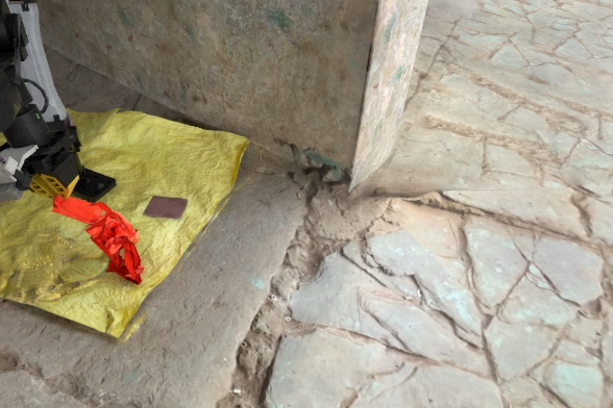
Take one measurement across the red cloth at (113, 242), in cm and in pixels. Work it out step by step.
Actual size ~ 16.2 cm
Edges: (73, 197), (141, 273)
Apparent size = sqrt((141 - 73)**2 + (273 - 197)**2) = 102 px
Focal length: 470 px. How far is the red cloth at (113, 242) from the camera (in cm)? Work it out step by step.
Depth = focal length * actual size / apparent size = 470 * 16.2 / 102 = 74.6 cm
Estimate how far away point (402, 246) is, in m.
0.940
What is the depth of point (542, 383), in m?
0.785
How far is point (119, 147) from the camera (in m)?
1.093
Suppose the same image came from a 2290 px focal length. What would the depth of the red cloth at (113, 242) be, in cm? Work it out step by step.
Depth = focal length * actual size / apparent size = 2290 * 16.2 / 102 = 363.7 cm
